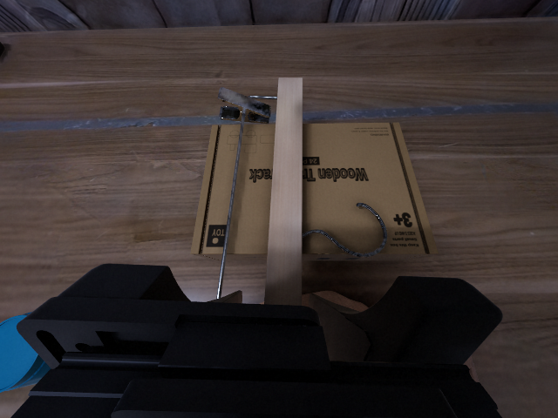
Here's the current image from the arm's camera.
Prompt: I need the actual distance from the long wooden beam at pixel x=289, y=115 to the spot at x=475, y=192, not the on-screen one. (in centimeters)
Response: 26 centimeters

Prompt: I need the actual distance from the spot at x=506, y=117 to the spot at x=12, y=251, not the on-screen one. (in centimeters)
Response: 71 centimeters

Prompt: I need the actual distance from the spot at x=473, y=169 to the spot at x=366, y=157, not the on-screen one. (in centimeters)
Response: 19 centimeters

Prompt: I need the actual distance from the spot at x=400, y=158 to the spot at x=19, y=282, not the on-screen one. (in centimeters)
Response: 45 centimeters

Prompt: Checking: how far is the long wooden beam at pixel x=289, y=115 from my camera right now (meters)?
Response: 0.19 meters

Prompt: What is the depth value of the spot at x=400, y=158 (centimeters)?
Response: 19 centimeters

